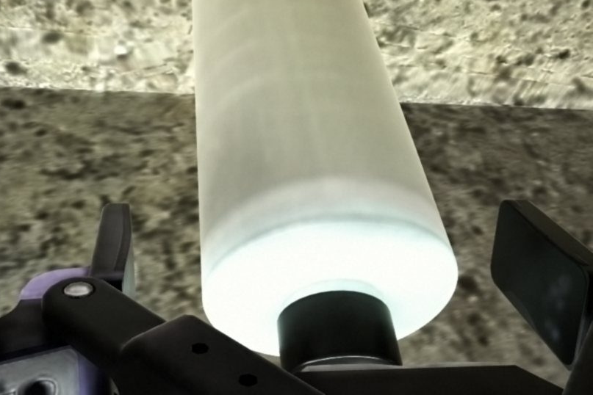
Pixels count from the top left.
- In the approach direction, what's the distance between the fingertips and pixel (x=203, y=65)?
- 4.6 centimeters
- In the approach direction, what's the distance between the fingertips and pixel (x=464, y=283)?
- 8.5 centimeters
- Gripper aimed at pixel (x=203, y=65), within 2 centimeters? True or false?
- False
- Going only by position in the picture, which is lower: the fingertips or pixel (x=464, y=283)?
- Pixel (x=464, y=283)
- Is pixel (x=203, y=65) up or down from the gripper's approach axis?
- Up
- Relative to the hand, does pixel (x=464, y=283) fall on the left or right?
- Right
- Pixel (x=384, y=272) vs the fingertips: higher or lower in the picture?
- Lower
